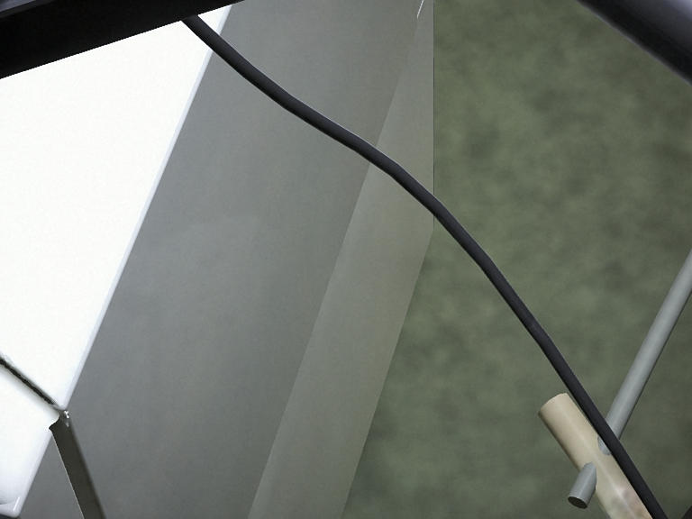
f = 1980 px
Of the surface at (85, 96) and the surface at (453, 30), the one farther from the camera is the surface at (453, 30).
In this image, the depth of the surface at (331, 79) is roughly 1.3 m.
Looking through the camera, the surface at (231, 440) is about 1.2 m away.
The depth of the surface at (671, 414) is 1.8 m.
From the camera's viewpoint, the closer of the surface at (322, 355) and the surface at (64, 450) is the surface at (64, 450).
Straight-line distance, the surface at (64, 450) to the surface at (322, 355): 0.6 m.
